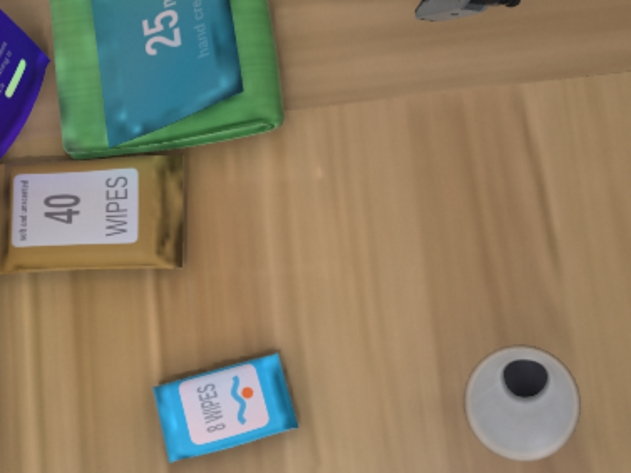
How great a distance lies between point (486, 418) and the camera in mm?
773

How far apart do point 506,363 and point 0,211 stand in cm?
34.9

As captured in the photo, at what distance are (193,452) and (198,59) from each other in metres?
0.257

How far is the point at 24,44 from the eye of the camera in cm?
80.6

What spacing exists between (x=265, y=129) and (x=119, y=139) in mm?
97

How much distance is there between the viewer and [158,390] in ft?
2.540

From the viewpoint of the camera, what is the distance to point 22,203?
0.792 m

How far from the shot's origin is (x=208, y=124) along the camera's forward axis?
0.794 meters

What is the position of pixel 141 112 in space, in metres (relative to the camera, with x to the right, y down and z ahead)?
(-0.116, -0.082, 0.798)

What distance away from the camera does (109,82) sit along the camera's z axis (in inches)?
31.65

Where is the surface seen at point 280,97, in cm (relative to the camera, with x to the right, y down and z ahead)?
(-2.4, -9.3, 80.5)

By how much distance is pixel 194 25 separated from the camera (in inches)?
31.64

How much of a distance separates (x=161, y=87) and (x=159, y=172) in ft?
0.187

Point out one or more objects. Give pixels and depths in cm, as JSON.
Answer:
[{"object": "light grey disc", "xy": [504, 383], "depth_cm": 77.6}, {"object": "teal sachet", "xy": [168, 29], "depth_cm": 80.5}, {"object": "bright blue wipes packet", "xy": [211, 413], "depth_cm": 76.8}, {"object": "gold-brown flat packet", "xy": [24, 236], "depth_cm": 78.8}]

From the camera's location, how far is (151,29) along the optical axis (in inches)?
31.74
